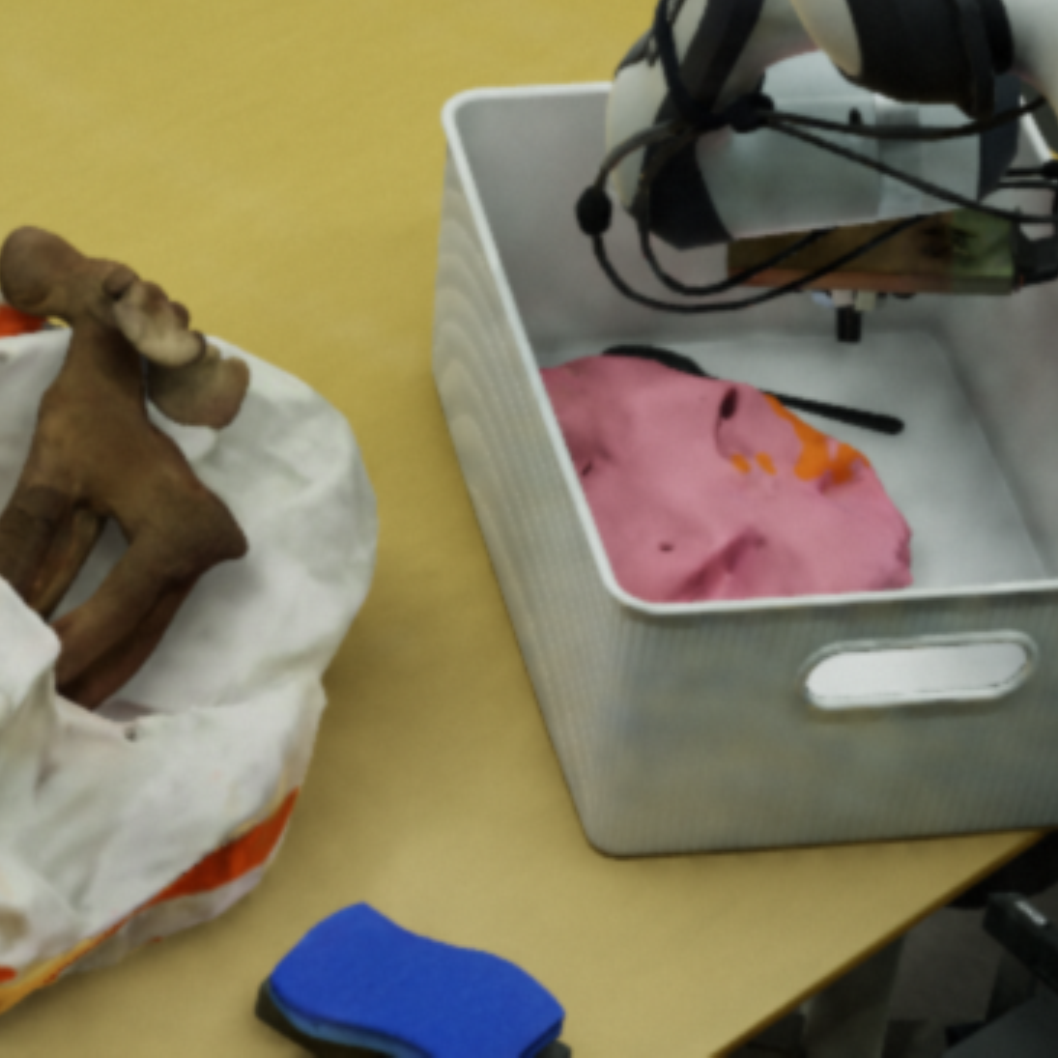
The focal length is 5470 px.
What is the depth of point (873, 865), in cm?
245.7
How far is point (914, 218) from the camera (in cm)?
248.4
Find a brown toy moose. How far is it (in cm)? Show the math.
Location: (71, 502)
Endpoints: (100, 704), (133, 271)
Size in the image = sqrt((133 - 100)**2 + (704 - 271)**2) = 434 px
True size ~ 19.3 cm
Distance = focal length * true size / size in the image = 5470 * 19.3 / 434 = 243.3 cm
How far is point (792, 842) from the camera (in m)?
2.456
